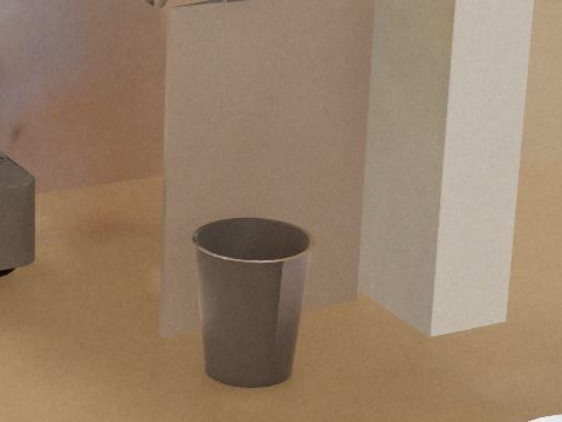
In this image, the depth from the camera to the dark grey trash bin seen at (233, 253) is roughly 4.32m.
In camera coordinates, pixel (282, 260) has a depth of 4.10m.
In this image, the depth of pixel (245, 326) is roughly 4.16m.
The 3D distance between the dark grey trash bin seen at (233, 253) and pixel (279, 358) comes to 0.25m.
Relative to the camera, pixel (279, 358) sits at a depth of 4.21m.
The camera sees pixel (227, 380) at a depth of 4.22m.
